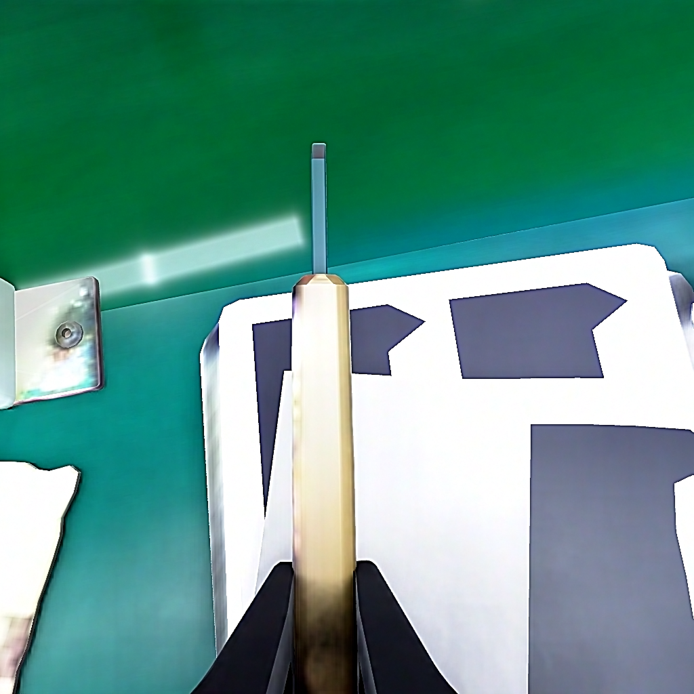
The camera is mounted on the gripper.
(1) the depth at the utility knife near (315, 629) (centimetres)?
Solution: The camera is 9.4 centimetres from the utility knife near (315, 629).
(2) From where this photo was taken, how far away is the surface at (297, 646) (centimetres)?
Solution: Looks like 9.4 centimetres.
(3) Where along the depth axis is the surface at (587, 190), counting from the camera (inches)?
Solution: Maybe 8.4 inches.
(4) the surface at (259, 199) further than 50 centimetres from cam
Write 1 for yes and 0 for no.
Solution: 0
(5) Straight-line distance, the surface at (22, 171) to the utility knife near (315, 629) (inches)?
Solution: Just about 8.7 inches.
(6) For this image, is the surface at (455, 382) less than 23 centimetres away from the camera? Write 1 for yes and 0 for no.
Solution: 1
